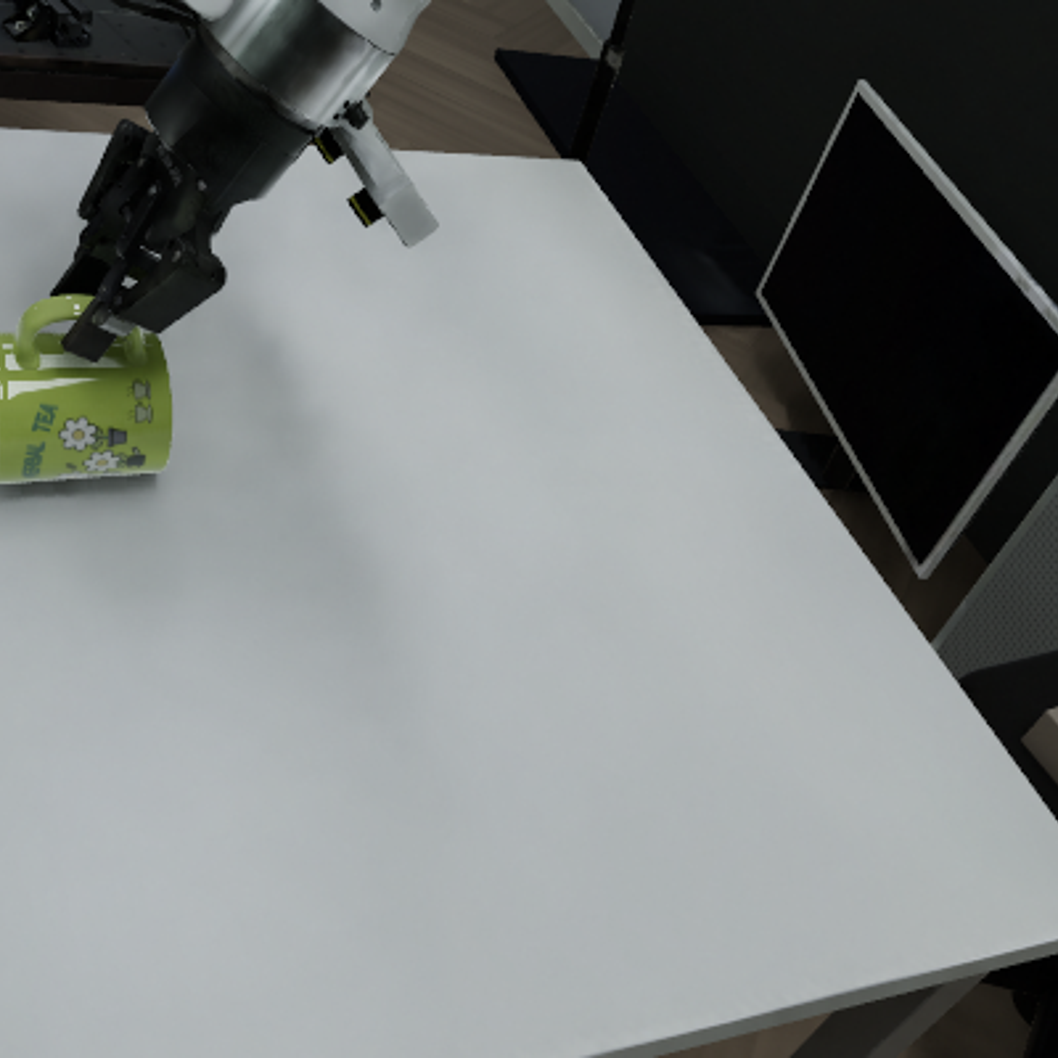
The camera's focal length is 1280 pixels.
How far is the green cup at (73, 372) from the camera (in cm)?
73.6
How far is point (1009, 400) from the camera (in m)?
1.71
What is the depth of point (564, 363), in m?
0.97
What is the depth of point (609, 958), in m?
0.62
